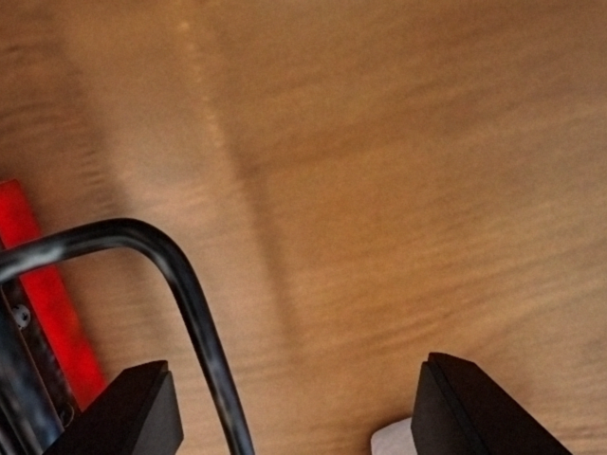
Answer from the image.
The picture puts the surface at column 402, row 93 at a depth of 12.4 cm.
The difference in camera distance, the surface at column 529, row 329 minus the surface at column 8, row 362, is 5.9 cm.
Going straight from the surface at column 8, row 362 to the surface at column 529, row 329 covers 17.3 cm.
By my estimate, the surface at column 270, row 189 is 13.2 cm from the camera.
The surface at column 316, row 287 has a depth from the camera of 14.6 cm.
The surface at column 2, row 49 lies at a distance from the surface at column 139, row 391 of about 11.0 cm.
